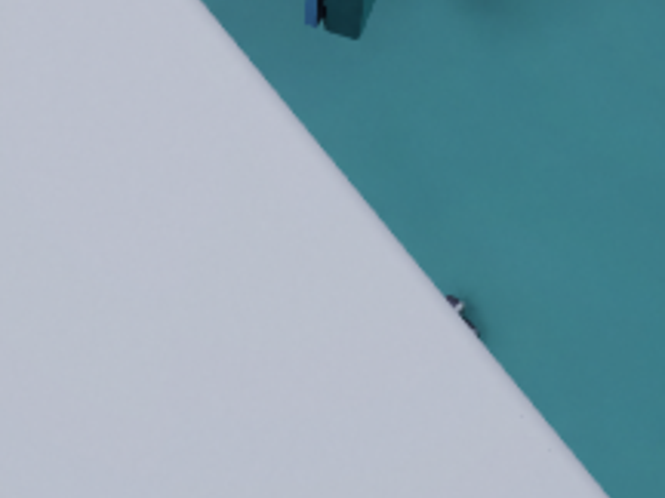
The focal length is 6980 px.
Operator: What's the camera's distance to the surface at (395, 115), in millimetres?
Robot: 1156 millimeters
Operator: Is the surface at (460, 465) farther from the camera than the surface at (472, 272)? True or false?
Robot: false
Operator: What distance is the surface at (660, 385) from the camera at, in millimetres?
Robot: 1135 millimeters
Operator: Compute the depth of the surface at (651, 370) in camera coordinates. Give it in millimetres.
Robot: 1136 millimeters
